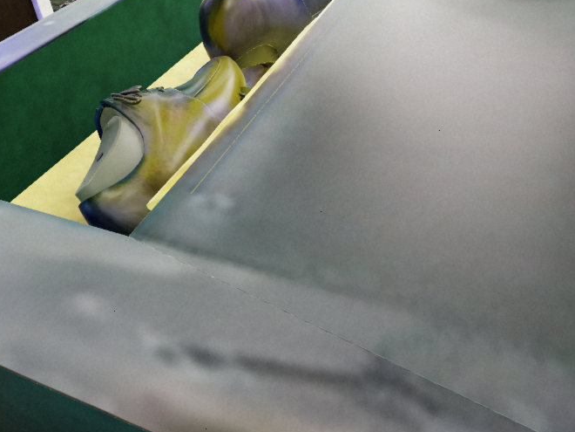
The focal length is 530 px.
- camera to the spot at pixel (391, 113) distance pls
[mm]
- 401 millimeters
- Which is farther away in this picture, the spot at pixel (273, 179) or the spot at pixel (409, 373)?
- The spot at pixel (273, 179)
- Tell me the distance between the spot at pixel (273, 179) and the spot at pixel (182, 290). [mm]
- 101 millimeters
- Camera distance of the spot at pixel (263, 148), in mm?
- 373 millimeters
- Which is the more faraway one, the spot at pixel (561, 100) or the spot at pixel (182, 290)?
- The spot at pixel (561, 100)
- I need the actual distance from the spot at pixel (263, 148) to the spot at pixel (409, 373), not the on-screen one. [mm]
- 189 millimeters
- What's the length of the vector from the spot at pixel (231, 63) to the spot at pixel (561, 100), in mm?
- 339 millimeters
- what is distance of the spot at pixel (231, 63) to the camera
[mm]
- 579 millimeters
